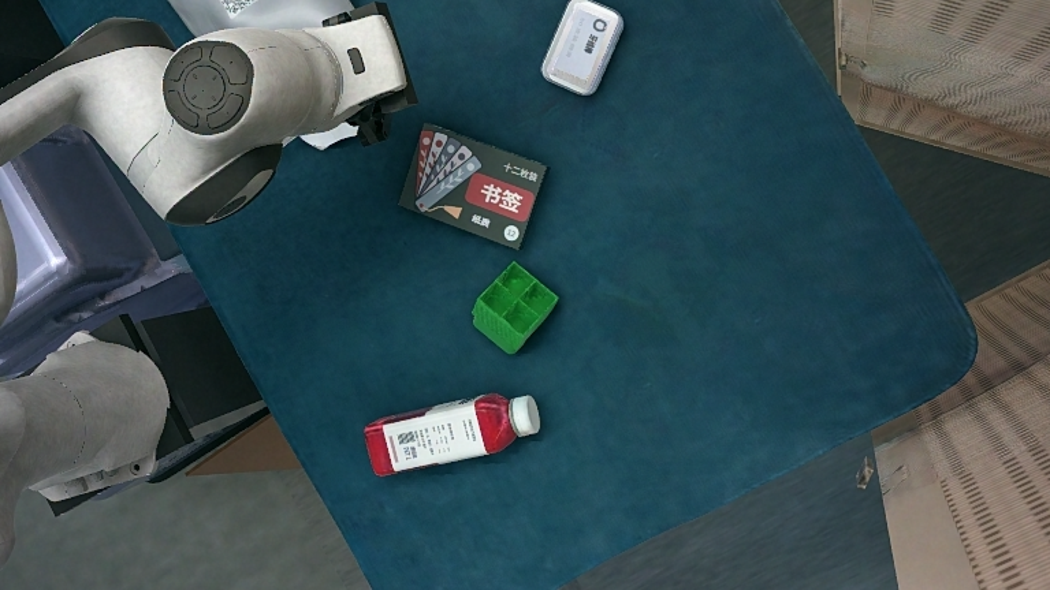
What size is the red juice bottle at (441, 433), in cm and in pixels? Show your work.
True size ≈ 16.4 cm
Edges: (368, 450), (513, 418)
Size in pixels = √((513 - 368)² + (450 - 418)²) = 148 px
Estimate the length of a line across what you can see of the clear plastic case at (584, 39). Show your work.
True size ≈ 9.0 cm
Edges: (564, 87), (600, 4)
Size in pixels = √((600 - 564)² + (87 - 4)²) = 90 px
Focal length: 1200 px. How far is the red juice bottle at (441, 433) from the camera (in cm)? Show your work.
Depth = focal length × true size / size in pixels = 1200 × 16.4 / 148 = 133.0 cm
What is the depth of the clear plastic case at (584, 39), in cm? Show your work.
Depth = focal length × true size / size in pixels = 1200 × 9.0 / 90 = 120.0 cm
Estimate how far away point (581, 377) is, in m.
1.284
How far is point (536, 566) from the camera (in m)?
1.316
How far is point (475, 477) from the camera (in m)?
1.324
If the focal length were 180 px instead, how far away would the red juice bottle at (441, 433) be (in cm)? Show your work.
Depth = focal length × true size / size in pixels = 180 × 16.4 / 148 = 19.9 cm
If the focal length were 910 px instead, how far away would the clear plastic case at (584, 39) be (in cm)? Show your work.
Depth = focal length × true size / size in pixels = 910 × 9.0 / 90 = 91.0 cm
